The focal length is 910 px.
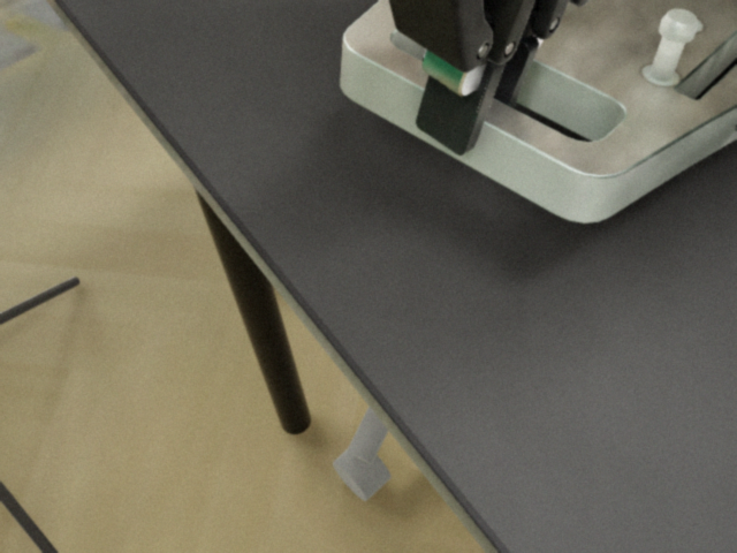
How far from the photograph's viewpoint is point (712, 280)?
1.195ft

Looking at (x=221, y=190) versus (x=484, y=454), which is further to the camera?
(x=221, y=190)

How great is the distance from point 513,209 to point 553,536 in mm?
140

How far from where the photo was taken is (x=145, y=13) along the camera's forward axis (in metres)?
0.474

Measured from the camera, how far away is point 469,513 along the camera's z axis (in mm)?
321

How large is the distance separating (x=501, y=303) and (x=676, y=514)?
102 mm

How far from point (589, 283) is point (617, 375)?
0.135 ft

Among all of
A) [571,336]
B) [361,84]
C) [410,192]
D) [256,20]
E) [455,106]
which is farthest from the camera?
[256,20]

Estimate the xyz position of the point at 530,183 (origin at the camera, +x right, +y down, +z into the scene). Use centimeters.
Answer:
(5.4, -3.1, 30.4)

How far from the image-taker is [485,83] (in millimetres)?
287

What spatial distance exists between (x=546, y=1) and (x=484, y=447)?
156 millimetres

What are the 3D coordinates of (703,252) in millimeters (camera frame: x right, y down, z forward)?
(136, -10, 372)

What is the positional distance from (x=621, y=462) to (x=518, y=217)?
11.3cm

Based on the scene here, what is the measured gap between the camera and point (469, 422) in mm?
339

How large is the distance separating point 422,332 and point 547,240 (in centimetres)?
6.8

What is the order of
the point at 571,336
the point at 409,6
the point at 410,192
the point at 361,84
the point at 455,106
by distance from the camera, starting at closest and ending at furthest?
the point at 409,6
the point at 455,106
the point at 361,84
the point at 571,336
the point at 410,192

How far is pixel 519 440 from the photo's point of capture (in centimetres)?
33.4

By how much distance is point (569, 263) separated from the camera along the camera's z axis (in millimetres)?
373

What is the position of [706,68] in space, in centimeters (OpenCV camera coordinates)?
(12.8, -7.9, 34.6)

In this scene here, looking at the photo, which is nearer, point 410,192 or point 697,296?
point 697,296

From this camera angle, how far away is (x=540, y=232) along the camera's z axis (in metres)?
0.383

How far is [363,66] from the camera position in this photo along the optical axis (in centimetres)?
32.5

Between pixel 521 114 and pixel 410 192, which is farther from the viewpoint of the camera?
pixel 410 192
